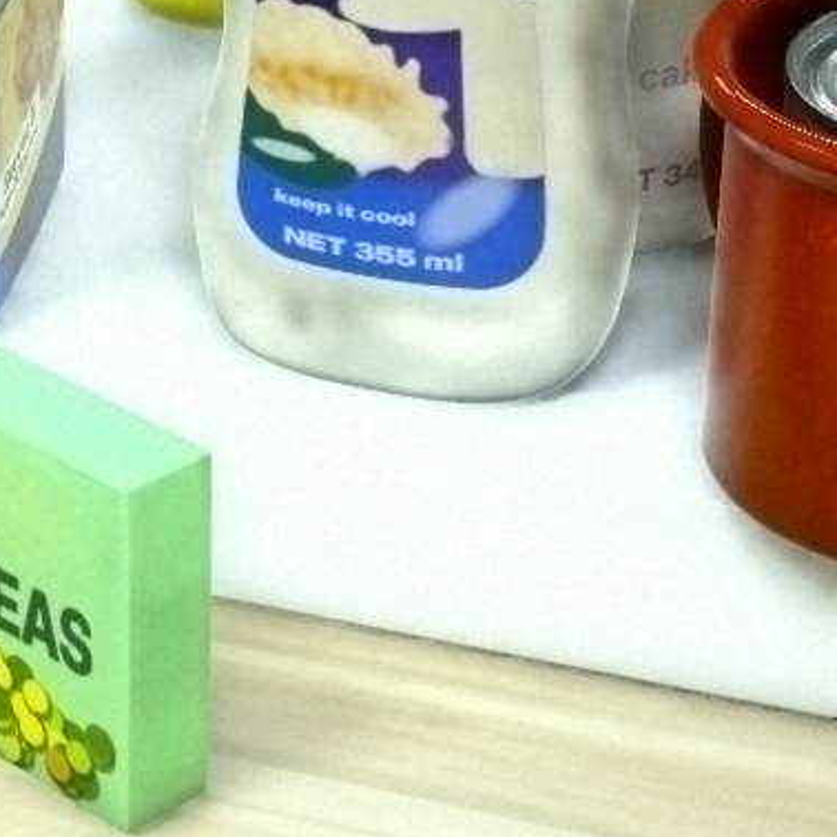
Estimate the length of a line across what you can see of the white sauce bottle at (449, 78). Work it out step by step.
Physical size: about 7.2 cm
Endpoints: (215, 72), (628, 84)
Size in the image = sqrt((628 - 215)^2 + (84 - 72)^2) = 413 px
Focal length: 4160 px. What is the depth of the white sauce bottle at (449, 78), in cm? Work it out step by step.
Depth = focal length * physical size / size in the image = 4160 * 7.2 / 413 = 72.5 cm
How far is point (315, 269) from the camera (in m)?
0.739
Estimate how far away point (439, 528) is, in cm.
73.1
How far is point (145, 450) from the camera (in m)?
0.669
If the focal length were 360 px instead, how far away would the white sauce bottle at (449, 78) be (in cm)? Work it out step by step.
Depth = focal length * physical size / size in the image = 360 * 7.2 / 413 = 6.3 cm
